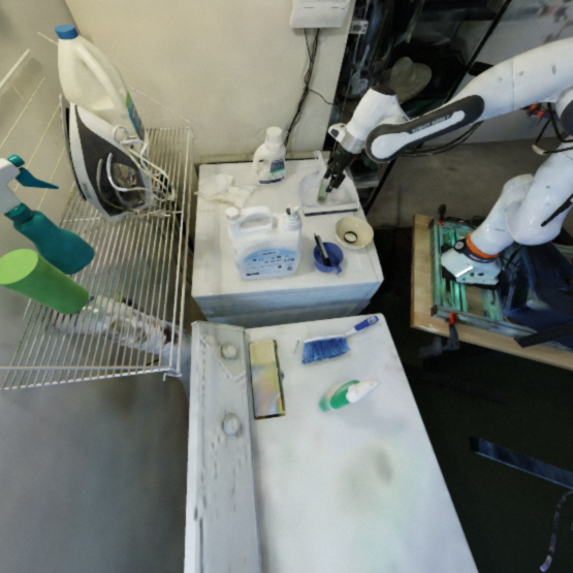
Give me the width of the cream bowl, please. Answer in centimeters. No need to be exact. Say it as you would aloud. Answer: Fourteen centimetres
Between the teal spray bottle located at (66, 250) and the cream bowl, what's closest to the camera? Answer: The teal spray bottle
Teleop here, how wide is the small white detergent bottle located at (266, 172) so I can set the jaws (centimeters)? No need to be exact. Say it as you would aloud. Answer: Fourteen centimetres
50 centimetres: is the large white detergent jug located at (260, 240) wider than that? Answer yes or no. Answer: No
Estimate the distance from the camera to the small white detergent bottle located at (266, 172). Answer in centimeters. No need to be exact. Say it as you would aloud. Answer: One hundred four centimetres
